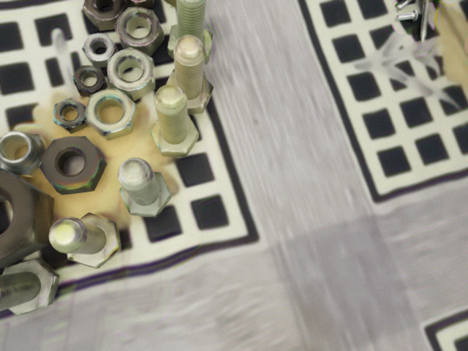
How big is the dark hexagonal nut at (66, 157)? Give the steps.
Physical size ~ 2.5 cm
Opposite edges: (52, 139), (92, 191)
Apparent size = sqrt((92 - 52)**2 + (191 - 139)**2) = 66 px
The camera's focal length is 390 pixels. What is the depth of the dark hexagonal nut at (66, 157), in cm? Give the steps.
Distance from the camera = focal length * physical size / apparent size = 390 * 2.5 / 66 = 14.8 cm
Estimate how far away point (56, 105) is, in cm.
15.8
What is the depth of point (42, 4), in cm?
17.3
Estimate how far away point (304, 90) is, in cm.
18.2
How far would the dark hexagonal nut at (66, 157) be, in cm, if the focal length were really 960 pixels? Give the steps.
Distance from the camera = focal length * physical size / apparent size = 960 * 2.5 / 66 = 36.4 cm
